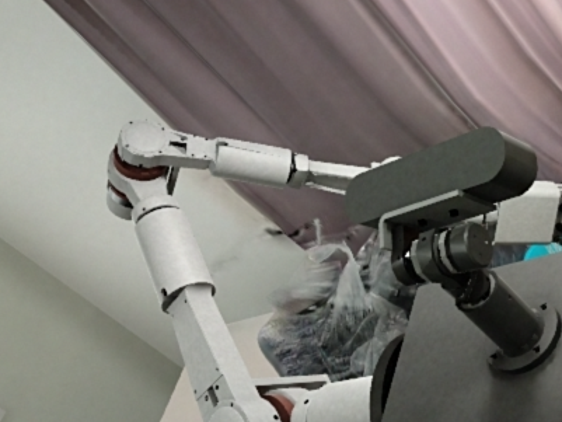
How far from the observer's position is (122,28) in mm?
1512

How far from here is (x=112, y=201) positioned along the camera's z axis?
1164 mm

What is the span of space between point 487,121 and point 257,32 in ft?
1.343

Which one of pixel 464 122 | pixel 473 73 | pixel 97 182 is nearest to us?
pixel 473 73

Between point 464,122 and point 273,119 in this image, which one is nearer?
point 464,122

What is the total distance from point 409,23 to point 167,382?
183.3 centimetres

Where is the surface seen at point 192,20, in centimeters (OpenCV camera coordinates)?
(-15.0, -32.4, 148.1)

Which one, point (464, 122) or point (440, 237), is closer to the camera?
point (440, 237)

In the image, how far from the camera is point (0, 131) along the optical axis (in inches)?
83.68

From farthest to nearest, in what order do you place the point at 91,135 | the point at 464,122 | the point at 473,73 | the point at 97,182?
the point at 97,182, the point at 91,135, the point at 464,122, the point at 473,73

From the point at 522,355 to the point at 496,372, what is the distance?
0.094ft

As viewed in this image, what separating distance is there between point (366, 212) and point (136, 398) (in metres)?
2.183

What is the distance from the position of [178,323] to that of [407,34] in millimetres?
566

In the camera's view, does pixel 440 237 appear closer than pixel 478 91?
Yes

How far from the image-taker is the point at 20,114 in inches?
80.50

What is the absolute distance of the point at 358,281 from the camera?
156.4 centimetres

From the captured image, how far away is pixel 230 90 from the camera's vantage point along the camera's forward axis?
156.9cm

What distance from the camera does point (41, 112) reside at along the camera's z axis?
2.014 metres

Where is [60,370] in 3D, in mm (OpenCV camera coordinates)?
(-632, 459, 2581)

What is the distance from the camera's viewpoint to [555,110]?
1.377m

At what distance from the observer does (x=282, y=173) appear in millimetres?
1123

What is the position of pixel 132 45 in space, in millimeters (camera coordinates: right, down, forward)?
(-261, -292, 1545)

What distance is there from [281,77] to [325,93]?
0.085 metres
